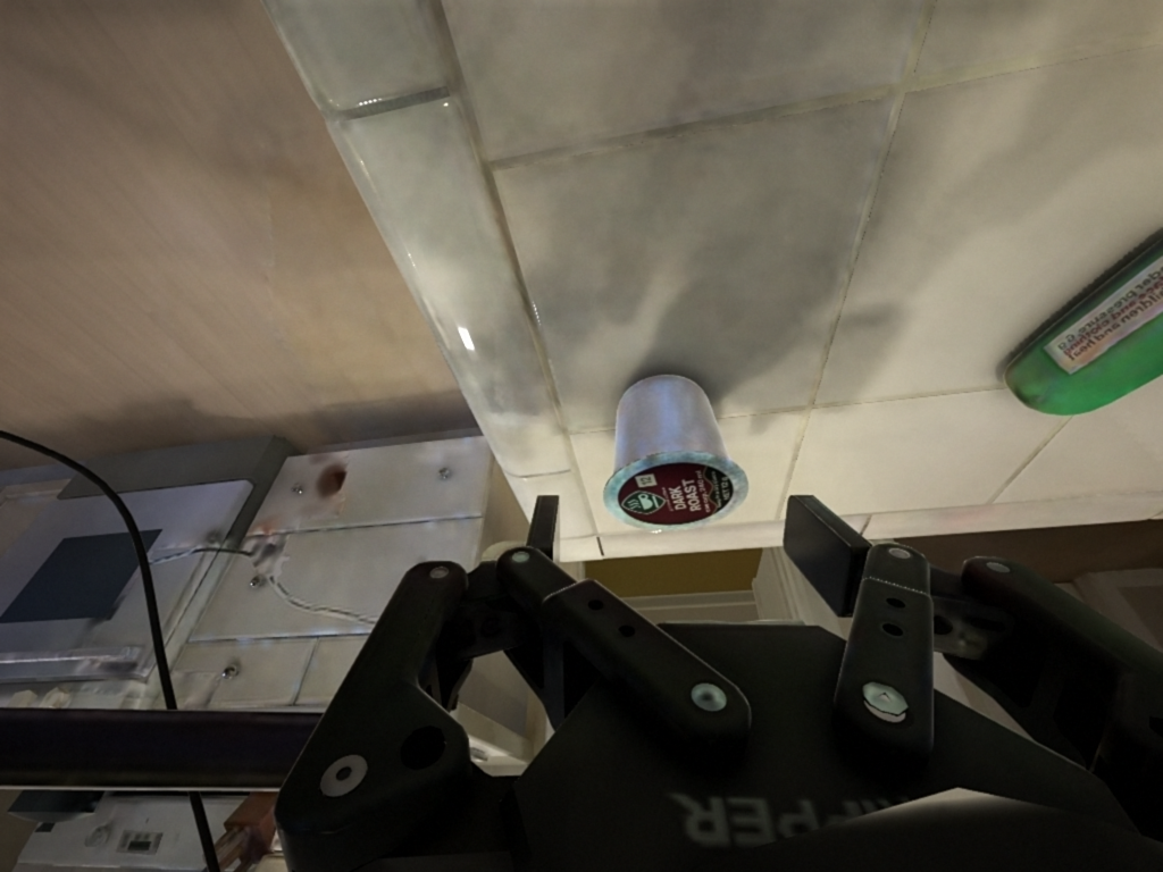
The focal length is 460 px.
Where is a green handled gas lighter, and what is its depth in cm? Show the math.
Pixel: (1078, 355)
Edge pixels: (1077, 304), (1143, 385)
Span in pixels = √((1143 - 1077)² + (385 - 304)²) = 104 px
Physical span ≈ 3.5 cm
Depth = focal length × physical span / span in pixels = 460 × 3.5 / 104 = 15.5 cm
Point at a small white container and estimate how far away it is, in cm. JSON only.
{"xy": [653, 421], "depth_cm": 16.2}
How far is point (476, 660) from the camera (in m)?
1.158
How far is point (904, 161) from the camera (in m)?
0.123
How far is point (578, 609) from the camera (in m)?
0.087
